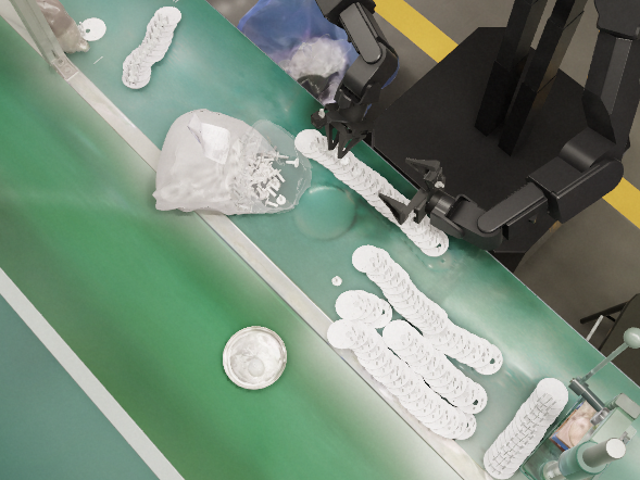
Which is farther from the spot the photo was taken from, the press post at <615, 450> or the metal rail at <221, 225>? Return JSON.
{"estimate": "metal rail"}
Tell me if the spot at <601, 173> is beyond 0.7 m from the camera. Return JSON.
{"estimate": true}
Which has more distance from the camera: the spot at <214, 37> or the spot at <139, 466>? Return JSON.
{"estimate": "spot at <214, 37>"}
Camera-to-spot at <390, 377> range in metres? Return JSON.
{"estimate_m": 1.63}
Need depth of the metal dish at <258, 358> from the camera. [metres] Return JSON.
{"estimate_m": 1.68}
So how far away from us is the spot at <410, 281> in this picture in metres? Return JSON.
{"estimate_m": 1.72}
